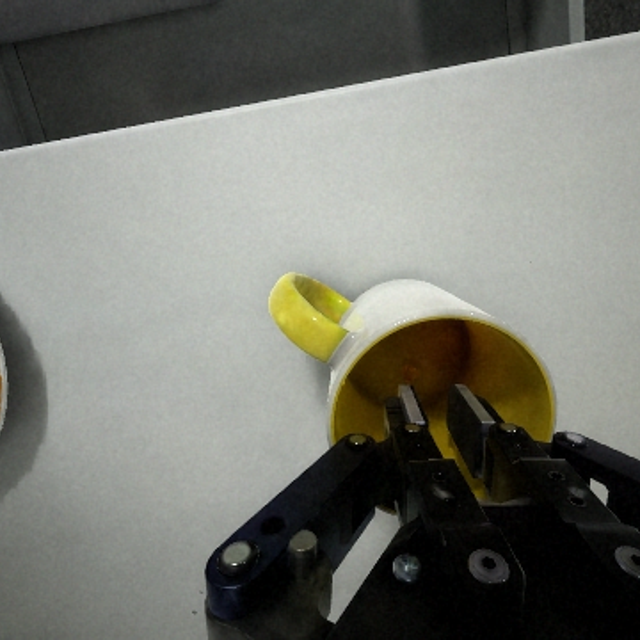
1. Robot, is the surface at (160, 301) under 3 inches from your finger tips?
Nope
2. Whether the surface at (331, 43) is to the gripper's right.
Nope
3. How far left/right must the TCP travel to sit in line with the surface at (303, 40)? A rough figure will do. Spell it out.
Left: three inches
